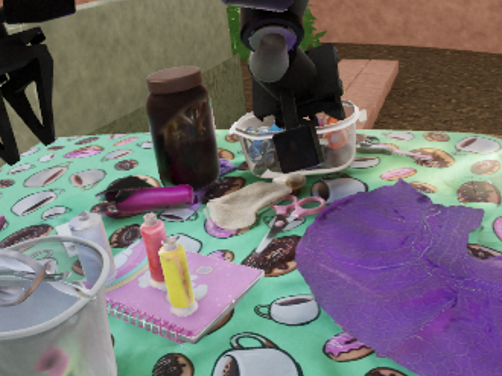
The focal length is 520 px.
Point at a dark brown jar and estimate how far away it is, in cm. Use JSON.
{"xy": [180, 149], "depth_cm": 59.2}
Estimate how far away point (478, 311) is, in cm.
36.5
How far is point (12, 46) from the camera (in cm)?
39.5
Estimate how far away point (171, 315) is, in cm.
40.9
